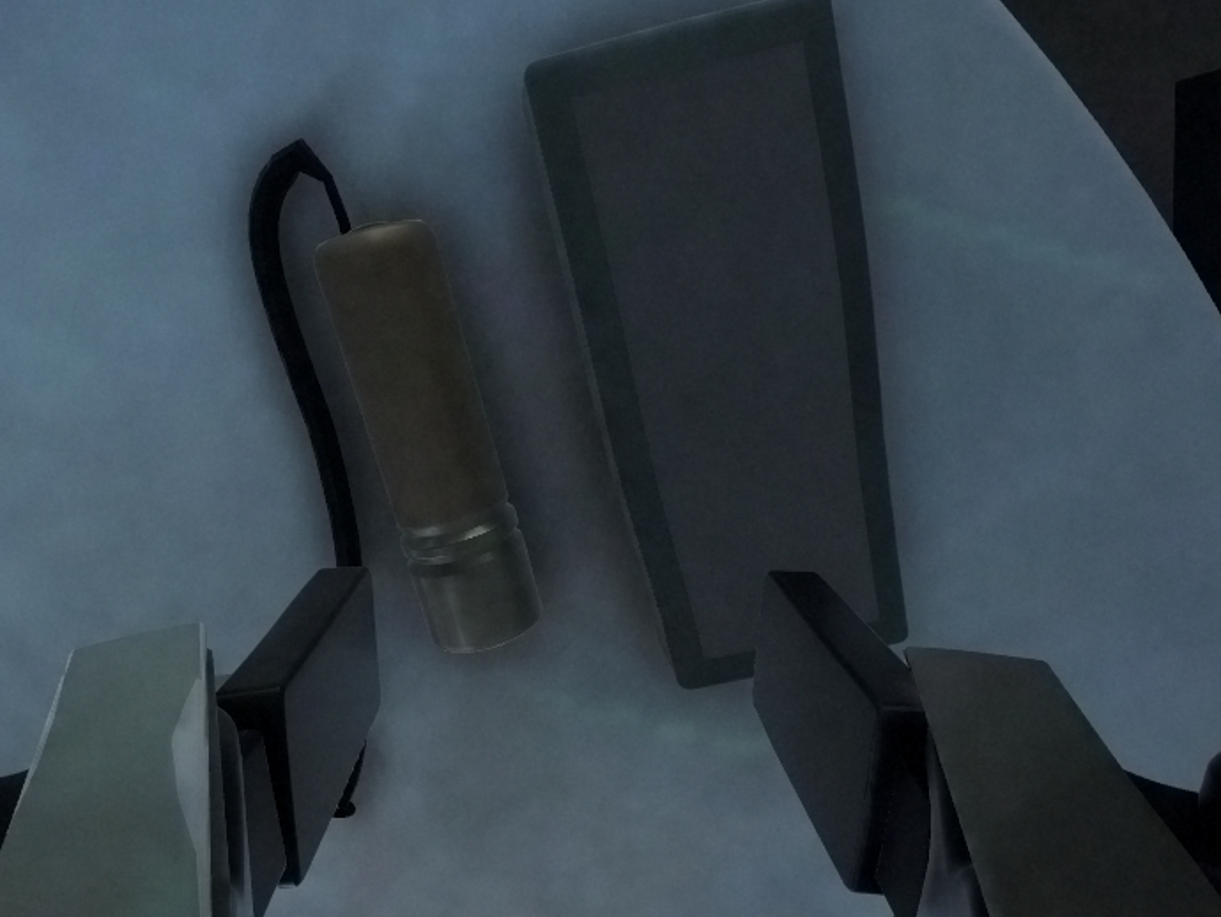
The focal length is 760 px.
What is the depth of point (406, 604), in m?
0.190
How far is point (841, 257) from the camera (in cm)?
13.7
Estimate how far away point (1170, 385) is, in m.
0.174
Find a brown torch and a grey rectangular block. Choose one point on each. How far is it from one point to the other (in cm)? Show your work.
Brown torch: pixel (413, 385), depth: about 14.7 cm
Grey rectangular block: pixel (714, 386), depth: about 14.3 cm
Difference in the image plane: about 5.8 cm
Depth difference = 14.7 - 14.3 = 0.4 cm
Straight-line distance = sqrt(difference in the image plane^2 + depth difference^2) = sqrt(5.8^2 + 0.4^2) = 5.8 cm
